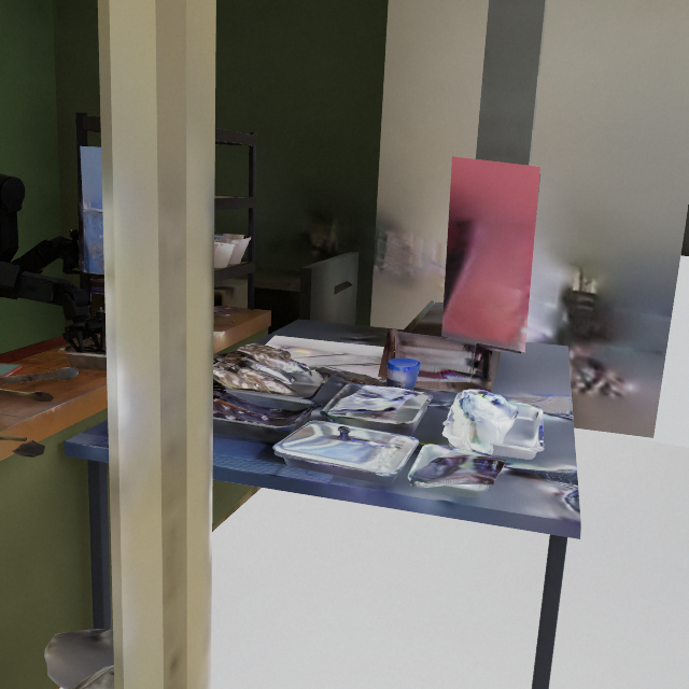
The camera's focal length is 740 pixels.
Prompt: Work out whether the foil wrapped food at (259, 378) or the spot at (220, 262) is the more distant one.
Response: It's the spot at (220, 262).

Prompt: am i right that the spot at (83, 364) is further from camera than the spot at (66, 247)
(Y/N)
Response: N

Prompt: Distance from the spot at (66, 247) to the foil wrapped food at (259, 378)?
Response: They're about 3.0 feet apart.

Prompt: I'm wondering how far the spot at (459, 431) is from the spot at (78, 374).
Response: roughly 3.7 feet

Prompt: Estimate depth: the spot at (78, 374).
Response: Roughly 7.2 feet from the viewpoint.

